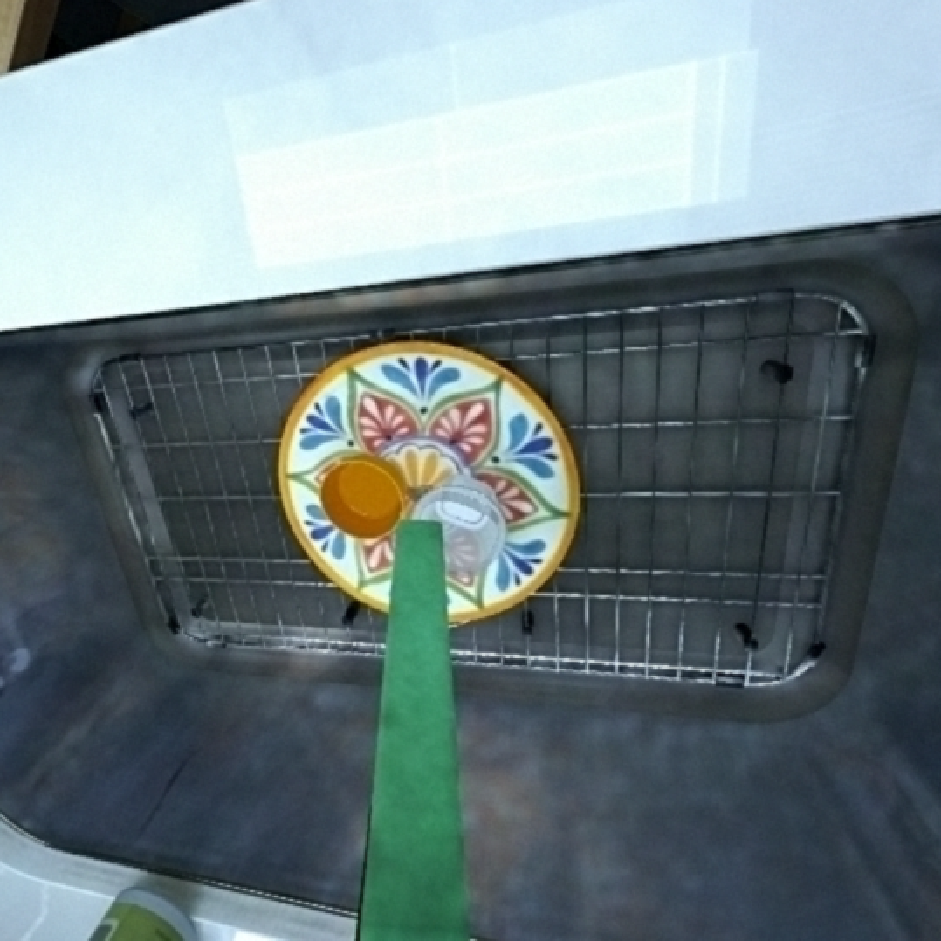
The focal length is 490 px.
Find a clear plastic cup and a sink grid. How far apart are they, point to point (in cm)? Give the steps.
Clear plastic cup: at (460, 542), depth: about 41.1 cm
Sink grid: at (767, 295), depth: about 32.9 cm
Offset across the image: about 27.2 cm
Depth offset = 41.1 - 32.9 = 8.2 cm
Total distance = sqrt(offset across the image^2 + depth offset^2) = sqrt(27.2^2 + 8.2^2) = 28.4 cm
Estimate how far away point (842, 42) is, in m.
0.12
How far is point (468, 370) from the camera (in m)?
0.38
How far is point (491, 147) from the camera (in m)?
0.15
